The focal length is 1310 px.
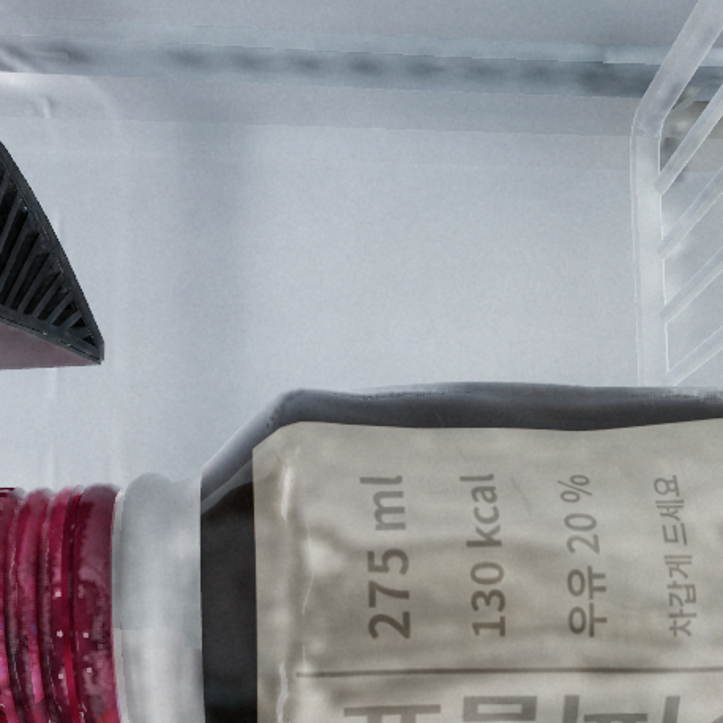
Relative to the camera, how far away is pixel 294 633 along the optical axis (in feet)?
0.52

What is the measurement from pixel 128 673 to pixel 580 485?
6.2 centimetres

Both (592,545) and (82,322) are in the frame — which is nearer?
(592,545)

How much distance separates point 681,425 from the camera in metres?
0.17

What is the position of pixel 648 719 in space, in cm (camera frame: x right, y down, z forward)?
(3.6, 4.5, 16.0)

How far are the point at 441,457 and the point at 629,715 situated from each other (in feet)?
0.13

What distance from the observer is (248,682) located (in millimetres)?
162

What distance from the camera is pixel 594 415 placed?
17.7cm

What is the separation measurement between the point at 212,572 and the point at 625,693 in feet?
0.18

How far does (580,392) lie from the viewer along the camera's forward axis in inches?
7.30

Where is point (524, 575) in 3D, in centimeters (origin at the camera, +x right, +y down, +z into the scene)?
(2.0, 2.6, 15.9)

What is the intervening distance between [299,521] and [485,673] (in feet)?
0.10

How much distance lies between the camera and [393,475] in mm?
166

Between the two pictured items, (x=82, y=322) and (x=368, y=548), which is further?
(x=82, y=322)

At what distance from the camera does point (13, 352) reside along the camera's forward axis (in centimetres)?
18.2

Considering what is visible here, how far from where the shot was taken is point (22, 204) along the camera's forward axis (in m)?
0.17

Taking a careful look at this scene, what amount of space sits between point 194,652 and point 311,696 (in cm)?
1.8

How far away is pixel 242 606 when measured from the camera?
0.535 ft

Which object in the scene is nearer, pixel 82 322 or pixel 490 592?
pixel 490 592

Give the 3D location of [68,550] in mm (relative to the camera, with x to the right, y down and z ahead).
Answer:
(-38, 25, 174)
